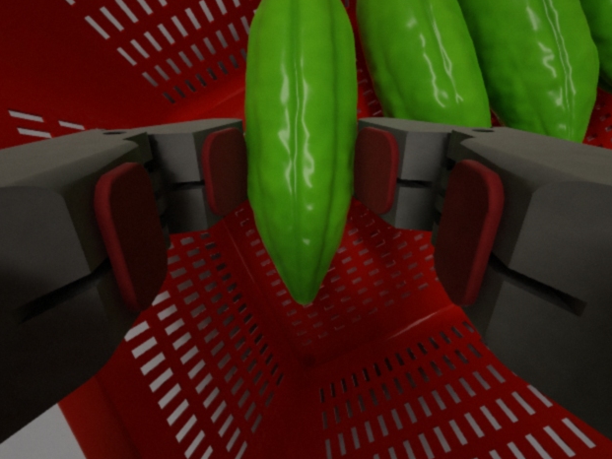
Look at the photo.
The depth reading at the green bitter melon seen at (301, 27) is 111 mm.
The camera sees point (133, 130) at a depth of 89 mm.
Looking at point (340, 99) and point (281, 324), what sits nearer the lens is point (340, 99).
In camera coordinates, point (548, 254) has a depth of 47 mm.
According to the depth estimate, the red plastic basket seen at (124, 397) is 100 mm from the camera.
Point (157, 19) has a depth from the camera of 134 mm.
